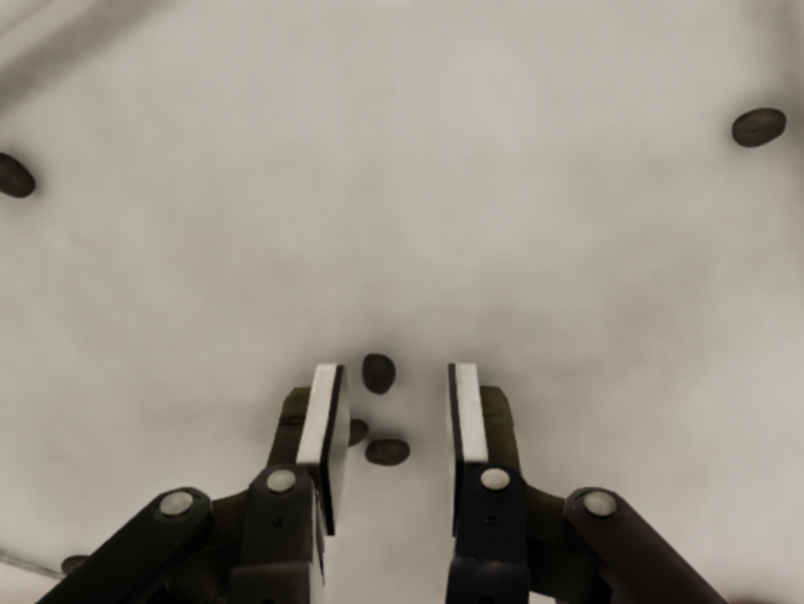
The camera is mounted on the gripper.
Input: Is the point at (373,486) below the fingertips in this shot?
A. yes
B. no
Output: A
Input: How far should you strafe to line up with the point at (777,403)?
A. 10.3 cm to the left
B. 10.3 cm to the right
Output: B
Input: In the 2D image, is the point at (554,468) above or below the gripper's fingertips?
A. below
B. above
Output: A
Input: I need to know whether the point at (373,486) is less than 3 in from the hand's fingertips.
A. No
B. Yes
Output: B
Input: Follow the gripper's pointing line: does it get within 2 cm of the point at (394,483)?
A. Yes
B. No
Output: B
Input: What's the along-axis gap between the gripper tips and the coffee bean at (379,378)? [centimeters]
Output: 0.5 cm
